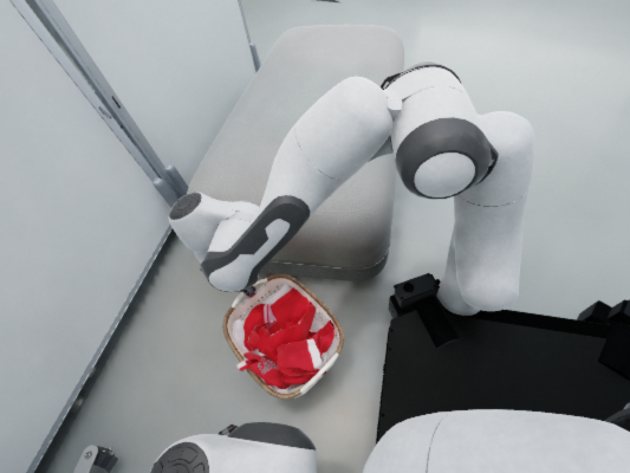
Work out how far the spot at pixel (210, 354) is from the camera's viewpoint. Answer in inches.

36.3

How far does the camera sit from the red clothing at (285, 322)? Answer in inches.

30.1

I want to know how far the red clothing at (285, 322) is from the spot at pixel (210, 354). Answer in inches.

12.1

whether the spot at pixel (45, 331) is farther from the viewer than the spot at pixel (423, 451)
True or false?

True.

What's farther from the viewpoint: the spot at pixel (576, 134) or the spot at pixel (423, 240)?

spot at pixel (576, 134)

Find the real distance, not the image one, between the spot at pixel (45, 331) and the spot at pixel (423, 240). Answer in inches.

41.9

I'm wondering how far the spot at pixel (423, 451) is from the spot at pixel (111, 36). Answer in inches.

44.5

